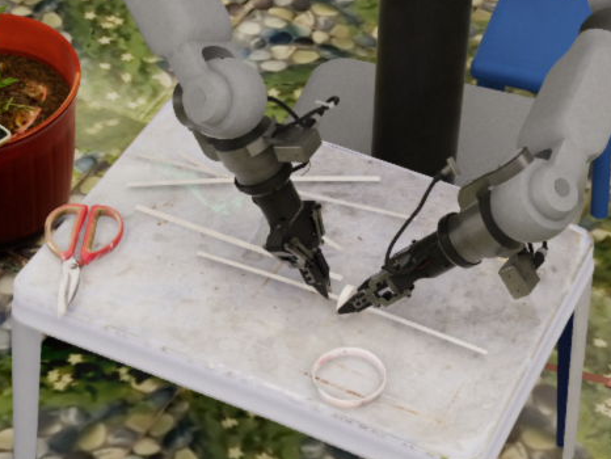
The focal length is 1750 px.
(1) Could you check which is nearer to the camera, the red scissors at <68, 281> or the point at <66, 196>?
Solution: The red scissors at <68, 281>
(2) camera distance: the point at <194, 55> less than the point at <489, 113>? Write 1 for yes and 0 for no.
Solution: 1
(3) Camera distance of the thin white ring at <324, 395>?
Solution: 2.08 meters
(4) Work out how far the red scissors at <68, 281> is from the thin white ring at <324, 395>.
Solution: 0.37 meters
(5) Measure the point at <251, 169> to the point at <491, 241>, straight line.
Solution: 0.29 meters
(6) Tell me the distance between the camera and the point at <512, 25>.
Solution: 3.00 meters
